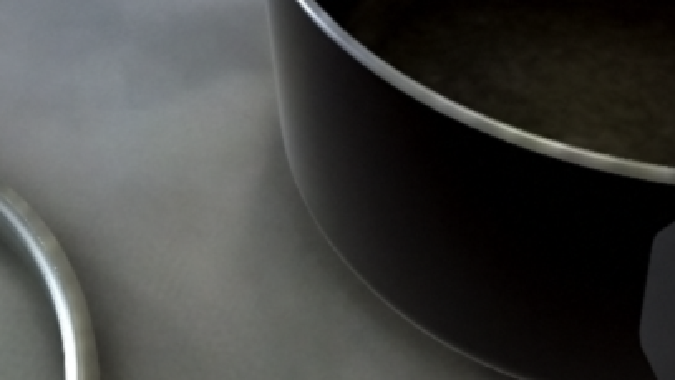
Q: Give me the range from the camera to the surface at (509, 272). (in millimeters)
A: 171
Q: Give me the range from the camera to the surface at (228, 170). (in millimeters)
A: 248
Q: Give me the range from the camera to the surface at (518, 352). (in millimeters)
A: 189
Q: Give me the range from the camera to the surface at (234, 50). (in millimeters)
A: 275
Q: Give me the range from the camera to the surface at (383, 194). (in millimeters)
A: 179
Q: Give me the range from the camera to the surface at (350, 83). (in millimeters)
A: 165
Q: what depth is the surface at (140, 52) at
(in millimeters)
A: 275
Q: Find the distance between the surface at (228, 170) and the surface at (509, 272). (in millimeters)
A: 97
